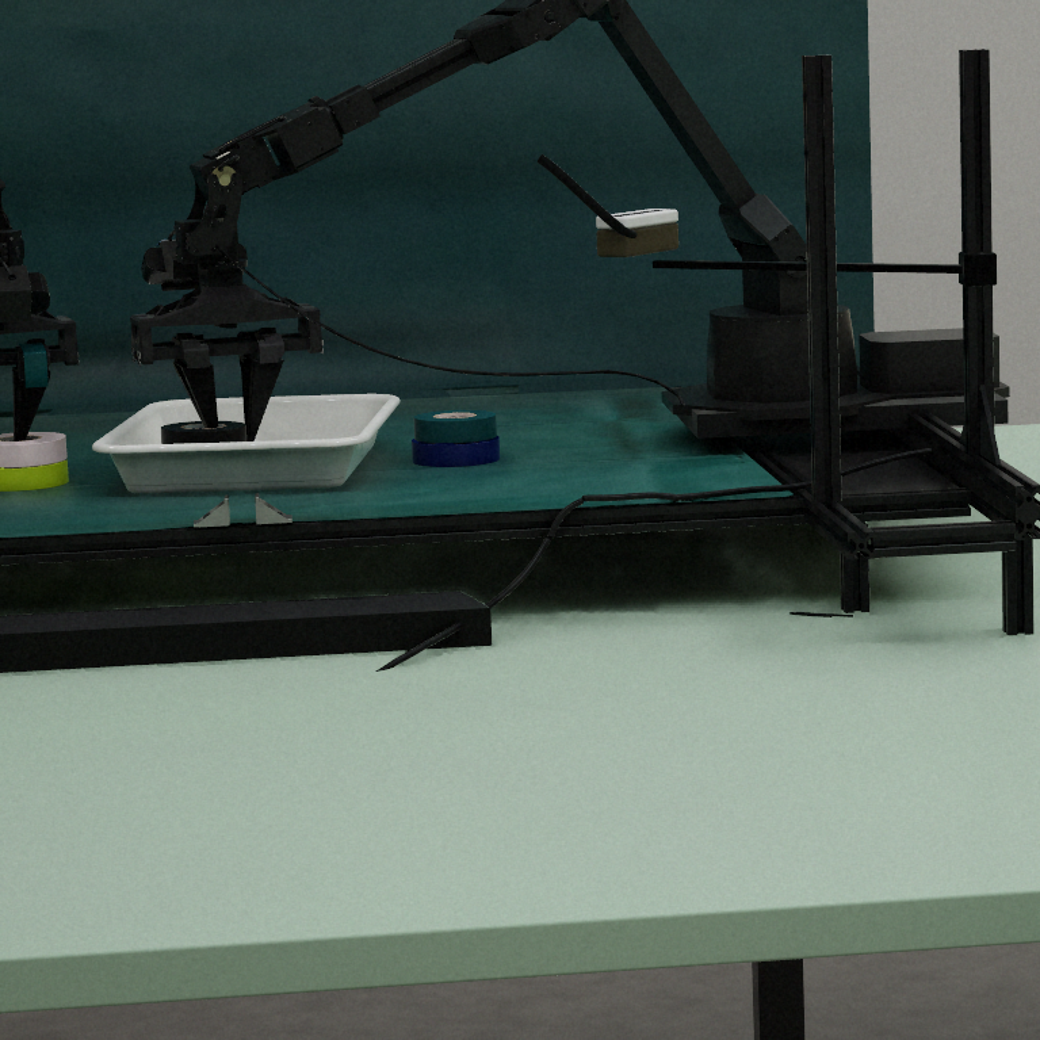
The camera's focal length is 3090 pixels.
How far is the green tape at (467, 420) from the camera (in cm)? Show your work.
Actual size ≈ 7.0 cm
Edges: (414, 426), (496, 426)
Size in pixels = 496 - 414 = 82 px
Distance from the camera = focal length · actual size / size in pixels = 3090 · 7.0 / 82 = 263.8 cm
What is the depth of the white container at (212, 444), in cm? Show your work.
Actual size ≈ 22.7 cm
Edges: (92, 448), (374, 440)
Size in pixels = √((374 - 92)² + (448 - 440)²) = 282 px
Distance from the camera = focal length · actual size / size in pixels = 3090 · 22.7 / 282 = 248.7 cm
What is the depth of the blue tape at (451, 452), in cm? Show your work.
Actual size ≈ 7.4 cm
Edges: (411, 453), (499, 450)
Size in pixels = √((499 - 411)² + (453 - 450)²) = 88 px
Distance from the camera = focal length · actual size / size in pixels = 3090 · 7.4 / 88 = 259.8 cm
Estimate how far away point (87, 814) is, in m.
1.878
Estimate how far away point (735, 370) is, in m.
2.675
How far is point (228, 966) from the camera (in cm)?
161.4
